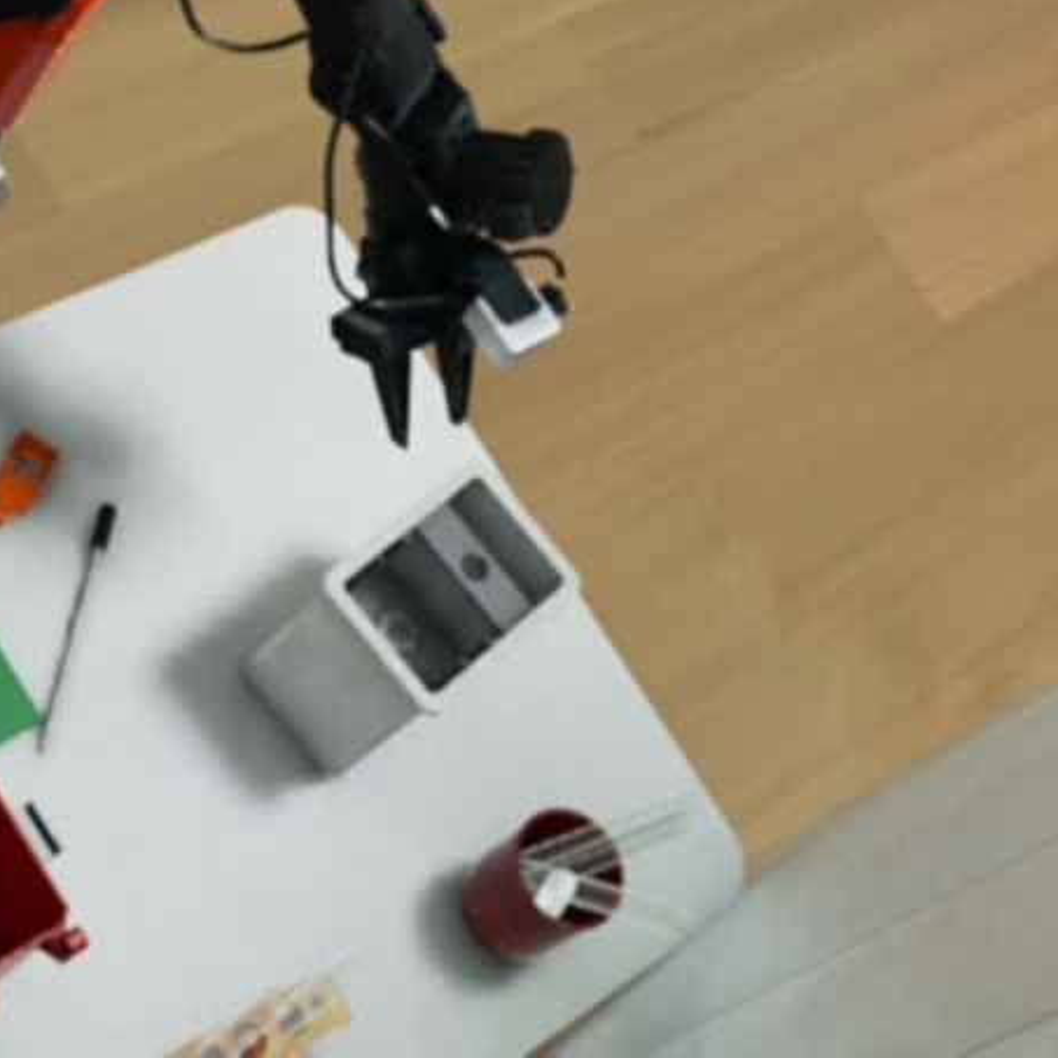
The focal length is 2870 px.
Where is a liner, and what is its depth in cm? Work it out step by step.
Position in the image: (321, 669)
Edge pixels: (285, 724), (532, 520)
Apparent size = √((532 - 285)² + (724 - 520)²) = 320 px
Physical size ≈ 21.0 cm
Distance from the camera = focal length · physical size / apparent size = 2870 · 21.0 / 320 = 188.3 cm
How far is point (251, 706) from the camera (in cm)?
188.6
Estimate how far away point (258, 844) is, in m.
1.841
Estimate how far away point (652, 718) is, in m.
2.038
